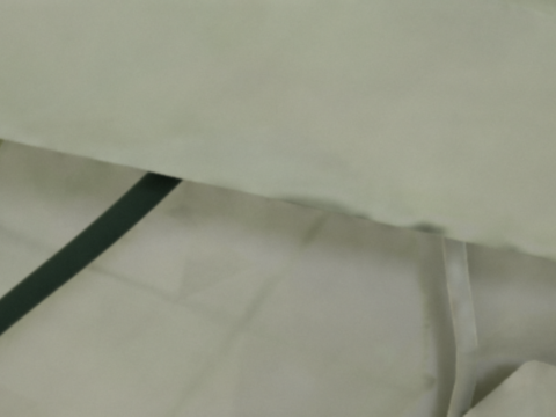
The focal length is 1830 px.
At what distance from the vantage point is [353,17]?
412 millimetres

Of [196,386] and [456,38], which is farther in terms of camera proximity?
[196,386]

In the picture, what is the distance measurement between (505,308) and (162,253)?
118 millimetres

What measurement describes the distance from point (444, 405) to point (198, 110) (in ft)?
0.86

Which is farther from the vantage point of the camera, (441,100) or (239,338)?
(239,338)

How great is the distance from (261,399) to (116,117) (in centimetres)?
25.4

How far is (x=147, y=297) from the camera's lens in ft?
2.05

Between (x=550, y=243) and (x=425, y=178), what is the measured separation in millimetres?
49

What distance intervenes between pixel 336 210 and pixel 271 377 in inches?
7.83

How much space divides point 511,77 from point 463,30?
2.2 cm

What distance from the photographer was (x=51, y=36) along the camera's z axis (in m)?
0.40

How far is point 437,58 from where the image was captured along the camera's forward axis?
42.7cm

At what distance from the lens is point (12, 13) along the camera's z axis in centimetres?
39.2

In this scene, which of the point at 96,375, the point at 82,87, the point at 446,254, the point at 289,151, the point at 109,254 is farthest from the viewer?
the point at 96,375

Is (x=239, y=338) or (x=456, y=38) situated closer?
(x=456, y=38)

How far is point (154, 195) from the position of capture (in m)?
0.48

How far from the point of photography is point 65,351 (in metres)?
0.64

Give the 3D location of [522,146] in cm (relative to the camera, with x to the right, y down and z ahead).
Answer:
(6.1, -1.5, 45.6)

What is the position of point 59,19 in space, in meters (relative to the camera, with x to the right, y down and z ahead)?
(-0.047, -0.041, 0.396)

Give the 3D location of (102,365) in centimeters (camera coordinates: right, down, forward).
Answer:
(-6.2, 5.5, 64.8)

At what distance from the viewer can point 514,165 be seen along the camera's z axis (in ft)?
1.51

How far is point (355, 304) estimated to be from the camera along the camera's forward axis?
0.62m

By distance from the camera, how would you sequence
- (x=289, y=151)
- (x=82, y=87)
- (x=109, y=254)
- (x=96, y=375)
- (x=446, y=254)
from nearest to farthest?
(x=82, y=87), (x=289, y=151), (x=446, y=254), (x=109, y=254), (x=96, y=375)
